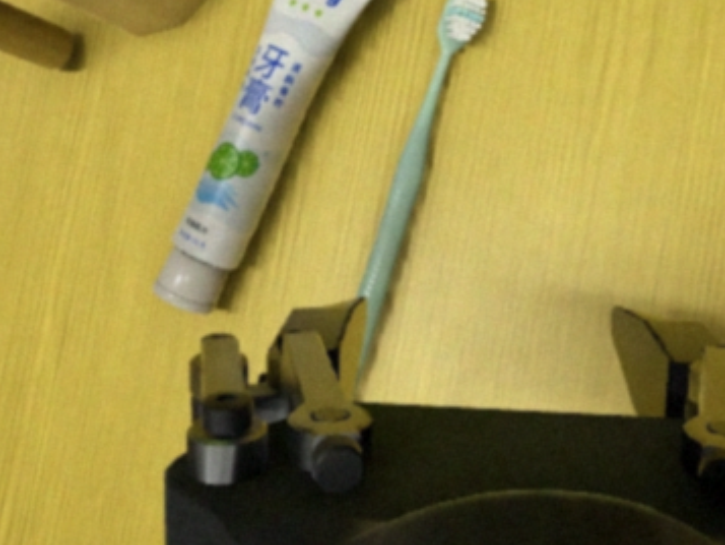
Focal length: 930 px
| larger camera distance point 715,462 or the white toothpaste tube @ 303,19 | white toothpaste tube @ 303,19 |
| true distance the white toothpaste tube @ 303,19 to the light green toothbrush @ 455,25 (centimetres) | 6 |
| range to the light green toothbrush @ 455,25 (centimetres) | 37 |
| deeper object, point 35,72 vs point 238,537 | point 35,72 |
